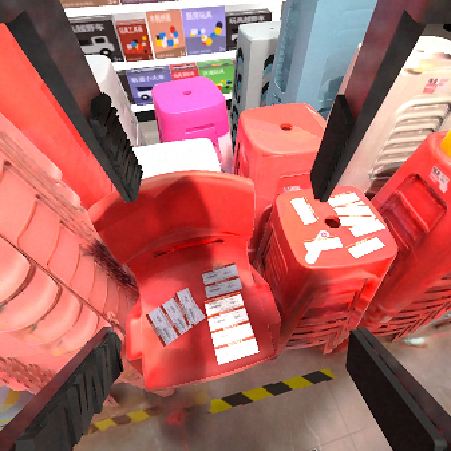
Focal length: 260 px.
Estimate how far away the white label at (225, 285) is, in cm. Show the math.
Real size: about 9.3 cm
Edge pixels: (206, 291), (240, 282)
Apparent size = sqrt((240 - 206)^2 + (291 - 282)^2) = 35 px
Depth = focal length * real size / apparent size = 260 * 9.3 / 35 = 69.1 cm
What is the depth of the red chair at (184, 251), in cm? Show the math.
Real size: about 44.5 cm
Edge pixels: (164, 172), (218, 378)
Apparent size = sqrt((218 - 164)^2 + (378 - 172)^2) = 213 px
Depth = focal length * real size / apparent size = 260 * 44.5 / 213 = 54.3 cm
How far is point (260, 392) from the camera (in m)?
1.15
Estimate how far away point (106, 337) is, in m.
0.10
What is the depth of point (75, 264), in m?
0.54
